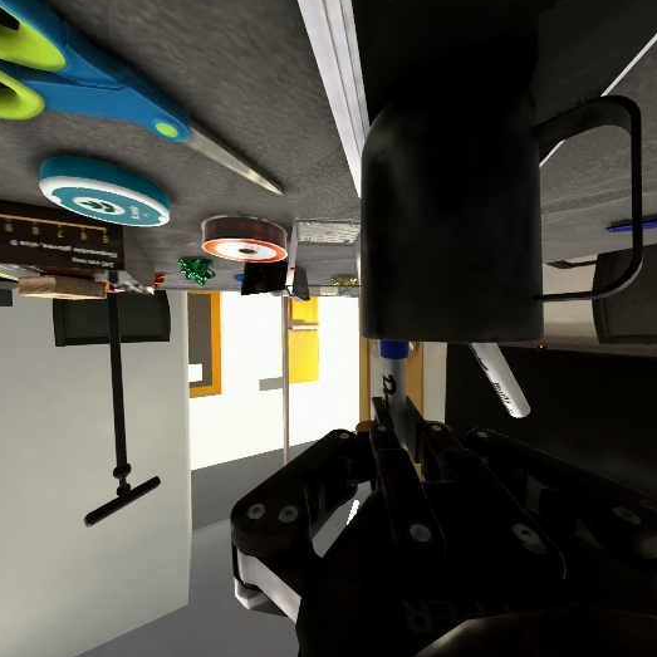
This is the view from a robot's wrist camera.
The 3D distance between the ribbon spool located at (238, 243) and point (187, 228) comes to 0.078 m.
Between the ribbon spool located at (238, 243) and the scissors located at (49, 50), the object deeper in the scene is the ribbon spool.
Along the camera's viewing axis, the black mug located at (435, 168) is 0.090 m out.
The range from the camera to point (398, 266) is 0.098 m.
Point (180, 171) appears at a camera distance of 0.195 m.
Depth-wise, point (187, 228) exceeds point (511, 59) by 0.220 m.
